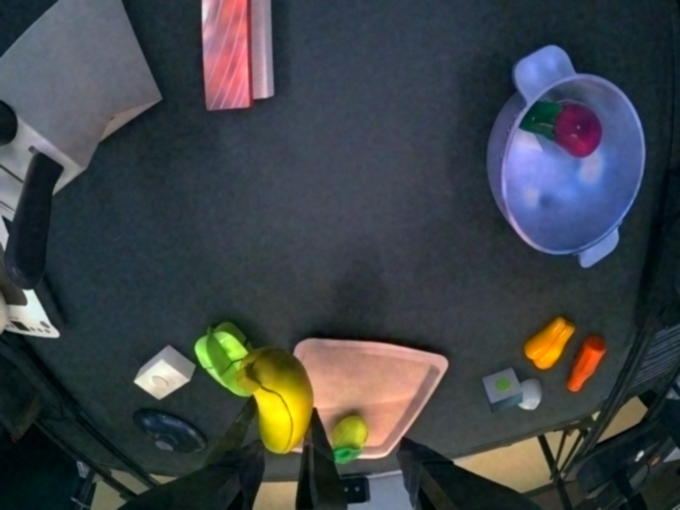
How far apart, point to point, are the knife at (34, 244) and the toy salmon slice at (221, 19)?
14.3cm.
Depth difference? the spot at pixel (161, 447) vs. the knife at (34, 244).
28.9cm.
How far away does the toy salmon slice at (221, 19) sit from the point where this was shot?
14.7cm.
